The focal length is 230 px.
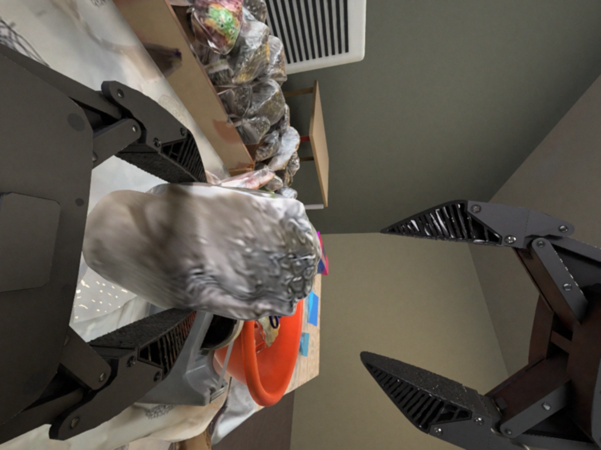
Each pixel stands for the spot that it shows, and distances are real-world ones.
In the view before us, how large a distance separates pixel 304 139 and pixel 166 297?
5.540ft

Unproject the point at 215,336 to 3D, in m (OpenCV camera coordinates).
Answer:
(-0.122, 0.160, 0.322)

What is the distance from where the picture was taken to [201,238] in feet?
0.490

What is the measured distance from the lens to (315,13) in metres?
1.054

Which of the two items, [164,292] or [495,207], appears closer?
[495,207]

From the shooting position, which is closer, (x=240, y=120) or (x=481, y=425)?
(x=481, y=425)

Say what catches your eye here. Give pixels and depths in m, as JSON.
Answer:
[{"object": "table", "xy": [316, 142], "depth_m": 1.806}, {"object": "long brown container", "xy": [169, 25], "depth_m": 0.296}]

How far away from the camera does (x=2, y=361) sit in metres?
0.049

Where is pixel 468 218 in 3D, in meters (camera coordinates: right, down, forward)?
(0.104, -0.004, 0.140)

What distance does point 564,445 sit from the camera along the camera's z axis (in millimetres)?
123

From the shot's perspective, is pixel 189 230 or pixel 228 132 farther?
pixel 228 132

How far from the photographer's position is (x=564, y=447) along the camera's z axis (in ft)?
0.404

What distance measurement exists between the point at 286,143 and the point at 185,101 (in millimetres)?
227

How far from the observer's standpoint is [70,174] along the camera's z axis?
6.1cm

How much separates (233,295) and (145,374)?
0.195 feet

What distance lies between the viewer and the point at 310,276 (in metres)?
0.167

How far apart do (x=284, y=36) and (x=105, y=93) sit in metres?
1.394

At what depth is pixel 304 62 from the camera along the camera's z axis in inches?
49.13
